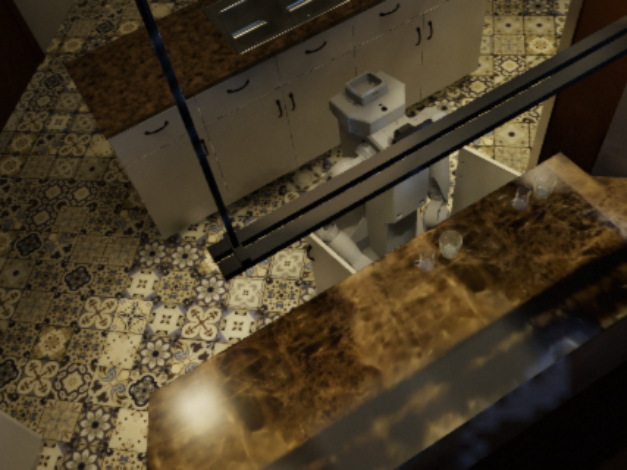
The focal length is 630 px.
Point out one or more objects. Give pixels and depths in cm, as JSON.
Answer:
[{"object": "clear glass tumbler", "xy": [448, 251], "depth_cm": 226.8}]

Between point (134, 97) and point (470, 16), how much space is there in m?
1.985

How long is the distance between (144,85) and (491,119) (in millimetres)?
2124

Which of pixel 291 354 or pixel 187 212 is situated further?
pixel 187 212

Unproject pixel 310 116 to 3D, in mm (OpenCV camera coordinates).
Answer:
(-17, -663, 3547)

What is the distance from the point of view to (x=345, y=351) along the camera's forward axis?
216.3cm

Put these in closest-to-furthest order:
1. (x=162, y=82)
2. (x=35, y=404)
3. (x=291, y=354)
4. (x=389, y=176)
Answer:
(x=389, y=176)
(x=291, y=354)
(x=162, y=82)
(x=35, y=404)

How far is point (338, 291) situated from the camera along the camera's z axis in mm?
2296

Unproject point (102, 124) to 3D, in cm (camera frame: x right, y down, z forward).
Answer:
(-98.9, -51.8, 292.3)

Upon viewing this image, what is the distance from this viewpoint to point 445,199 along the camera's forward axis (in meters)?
2.794

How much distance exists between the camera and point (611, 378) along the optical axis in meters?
3.002

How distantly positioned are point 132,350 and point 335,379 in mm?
1621

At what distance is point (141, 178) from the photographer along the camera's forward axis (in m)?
3.188

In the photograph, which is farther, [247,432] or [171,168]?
[171,168]

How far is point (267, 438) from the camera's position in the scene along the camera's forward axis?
6.649ft

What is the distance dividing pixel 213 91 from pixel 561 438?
2.268 metres

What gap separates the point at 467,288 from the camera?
7.372 ft

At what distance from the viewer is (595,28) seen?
6.782 feet
